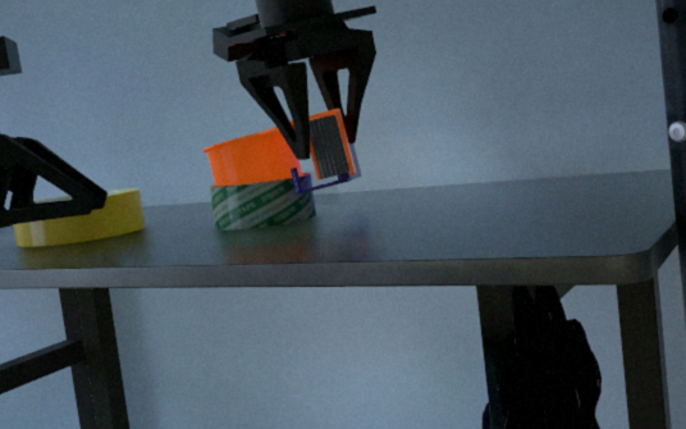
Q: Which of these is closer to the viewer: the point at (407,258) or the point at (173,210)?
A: the point at (407,258)
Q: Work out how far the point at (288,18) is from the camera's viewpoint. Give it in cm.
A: about 60.7 cm
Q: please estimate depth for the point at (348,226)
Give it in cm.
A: about 62.8 cm
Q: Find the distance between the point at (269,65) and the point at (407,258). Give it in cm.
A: about 21.7 cm
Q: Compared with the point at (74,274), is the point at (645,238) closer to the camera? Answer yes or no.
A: yes
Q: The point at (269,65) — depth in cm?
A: about 60.5 cm
